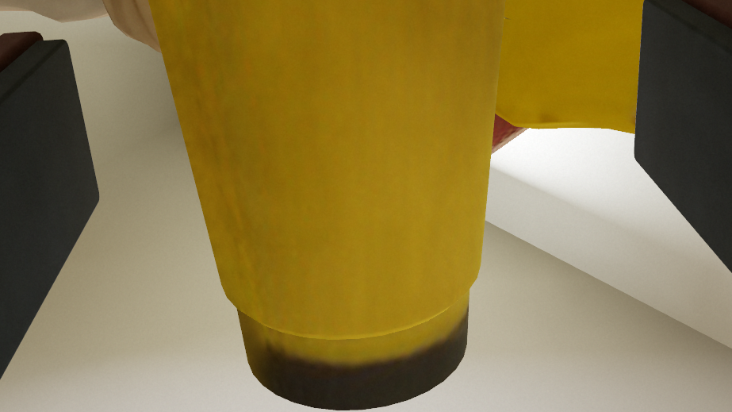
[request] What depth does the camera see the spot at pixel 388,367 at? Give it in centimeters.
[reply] 11.5
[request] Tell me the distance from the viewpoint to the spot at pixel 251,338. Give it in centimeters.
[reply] 12.1
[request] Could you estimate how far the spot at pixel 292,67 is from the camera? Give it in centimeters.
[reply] 9.3
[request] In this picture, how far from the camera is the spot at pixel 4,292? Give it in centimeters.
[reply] 7.6
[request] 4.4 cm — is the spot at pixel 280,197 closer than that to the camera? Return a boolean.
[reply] false
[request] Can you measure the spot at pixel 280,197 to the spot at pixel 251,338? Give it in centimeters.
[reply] 2.8
